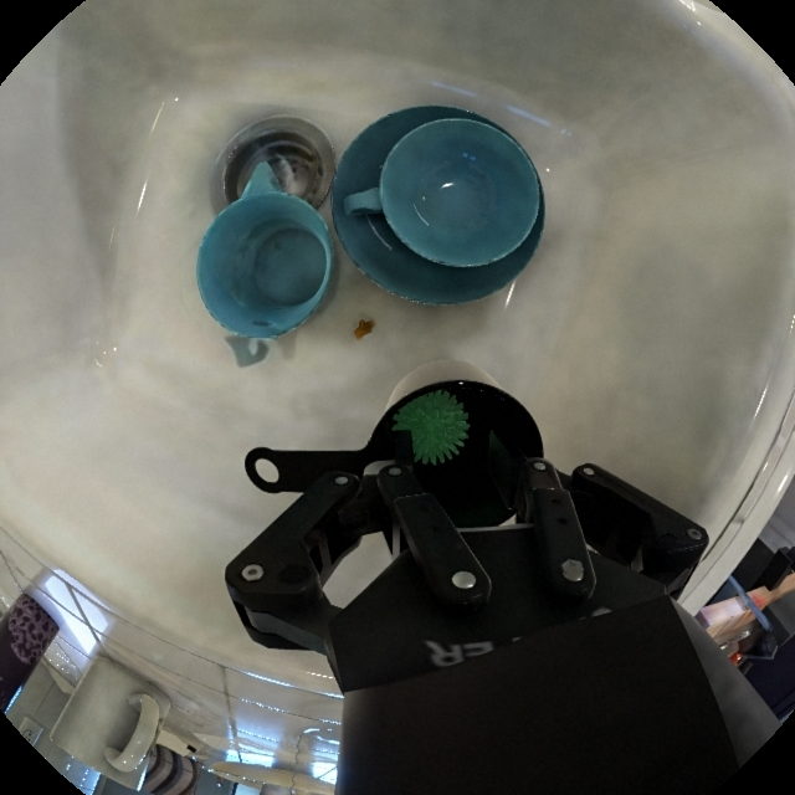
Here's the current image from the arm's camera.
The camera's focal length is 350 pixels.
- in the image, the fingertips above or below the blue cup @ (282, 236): below
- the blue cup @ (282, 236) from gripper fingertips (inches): 8.2
